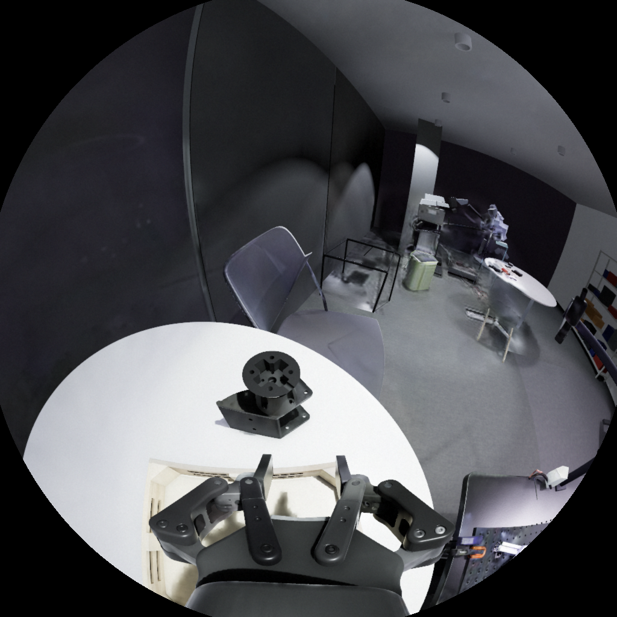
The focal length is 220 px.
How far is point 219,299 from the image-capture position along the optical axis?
123.5 cm

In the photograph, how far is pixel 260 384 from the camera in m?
0.274

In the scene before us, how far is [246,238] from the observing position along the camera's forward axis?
4.247 feet

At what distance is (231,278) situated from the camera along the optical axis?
0.568 meters

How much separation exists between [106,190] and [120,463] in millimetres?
838

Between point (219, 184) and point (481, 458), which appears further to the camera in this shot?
point (481, 458)

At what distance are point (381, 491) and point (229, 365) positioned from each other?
1.392 ft

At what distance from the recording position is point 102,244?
552 millimetres

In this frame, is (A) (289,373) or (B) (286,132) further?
(B) (286,132)

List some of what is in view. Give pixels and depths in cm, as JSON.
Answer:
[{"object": "chair", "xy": [270, 275], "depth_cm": 75.2}, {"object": "black angular support", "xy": [238, 416], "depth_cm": 29.8}]

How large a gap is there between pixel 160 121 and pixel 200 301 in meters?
0.916

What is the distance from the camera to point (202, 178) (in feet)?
2.720

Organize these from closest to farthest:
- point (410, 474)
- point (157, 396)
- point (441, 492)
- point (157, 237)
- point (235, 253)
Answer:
point (410, 474), point (157, 396), point (235, 253), point (157, 237), point (441, 492)

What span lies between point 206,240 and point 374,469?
113.0 centimetres

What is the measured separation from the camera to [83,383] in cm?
33.6

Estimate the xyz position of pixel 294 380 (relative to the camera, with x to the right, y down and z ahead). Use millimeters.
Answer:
(-17, 88, 262)

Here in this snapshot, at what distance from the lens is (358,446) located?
0.325 metres

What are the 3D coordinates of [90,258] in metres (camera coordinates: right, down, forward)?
(-0.800, -0.183, 0.523)
